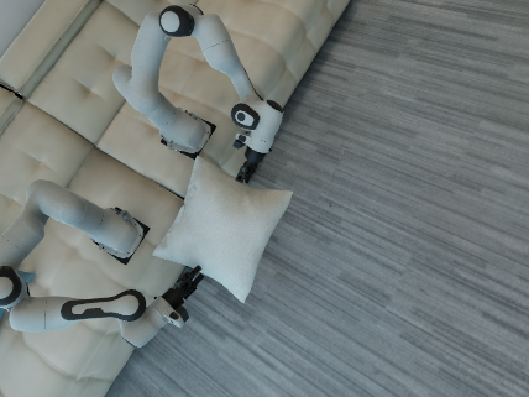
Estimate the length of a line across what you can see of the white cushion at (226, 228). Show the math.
True size ≈ 36.6 cm
Opposite edges: (180, 207), (265, 246)
Size in pixels = √((265 - 180)² + (246 - 207)²) = 94 px
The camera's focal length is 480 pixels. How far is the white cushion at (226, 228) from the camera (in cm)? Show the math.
Distance = focal length × true size / size in pixels = 480 × 36.6 / 94 = 186.9 cm
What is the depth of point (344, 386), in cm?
183.0
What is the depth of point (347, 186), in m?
2.190
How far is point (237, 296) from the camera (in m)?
1.743
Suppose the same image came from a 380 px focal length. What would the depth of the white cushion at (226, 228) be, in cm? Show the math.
Distance = focal length × true size / size in pixels = 380 × 36.6 / 94 = 148.0 cm
